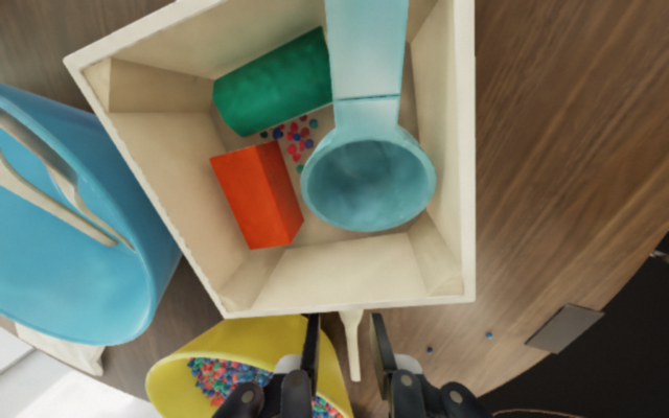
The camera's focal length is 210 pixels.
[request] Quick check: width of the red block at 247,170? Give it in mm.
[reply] Maybe 39mm.
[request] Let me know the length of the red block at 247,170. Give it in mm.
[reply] Around 59mm, longest side.
